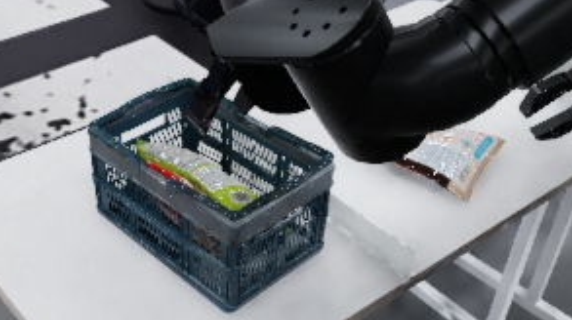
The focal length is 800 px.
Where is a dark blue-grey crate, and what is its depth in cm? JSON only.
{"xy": [133, 209], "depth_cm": 115.2}
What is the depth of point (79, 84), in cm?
297.2
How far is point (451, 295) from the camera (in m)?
2.168
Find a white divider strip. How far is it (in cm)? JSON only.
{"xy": [401, 258], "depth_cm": 114.5}
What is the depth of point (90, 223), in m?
1.231
